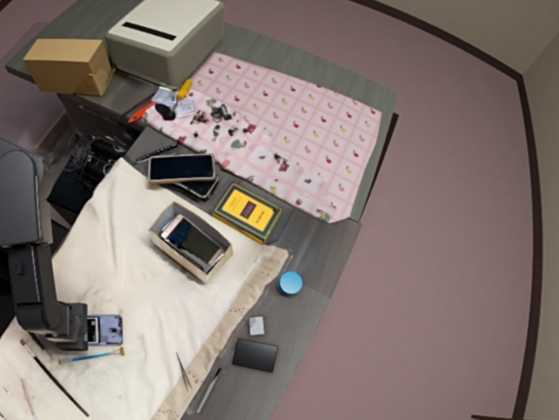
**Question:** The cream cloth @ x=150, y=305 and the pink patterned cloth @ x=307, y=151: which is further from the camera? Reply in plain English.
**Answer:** The pink patterned cloth, it's more distant.

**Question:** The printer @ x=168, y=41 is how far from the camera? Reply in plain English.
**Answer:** Looks like 95.8 cm.

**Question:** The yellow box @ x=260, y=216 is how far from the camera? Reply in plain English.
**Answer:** I'd estimate 92.7 cm.

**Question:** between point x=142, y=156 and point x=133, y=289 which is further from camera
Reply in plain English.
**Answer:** It's point x=142, y=156.

